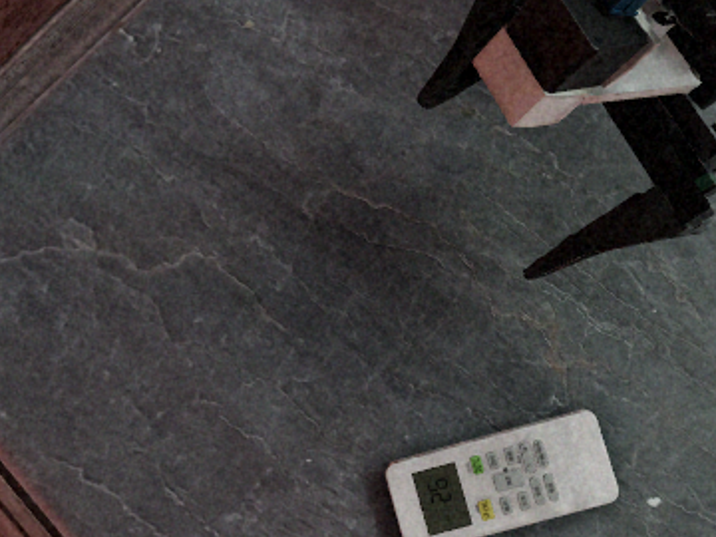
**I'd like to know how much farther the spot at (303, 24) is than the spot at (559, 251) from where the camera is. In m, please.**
0.186m

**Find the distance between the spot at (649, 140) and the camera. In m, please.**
0.348m

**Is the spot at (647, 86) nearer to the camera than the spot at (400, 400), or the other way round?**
The spot at (647, 86)

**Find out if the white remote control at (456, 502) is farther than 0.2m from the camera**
Yes

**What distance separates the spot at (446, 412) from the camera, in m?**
0.549m

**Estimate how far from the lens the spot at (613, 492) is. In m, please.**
0.517m

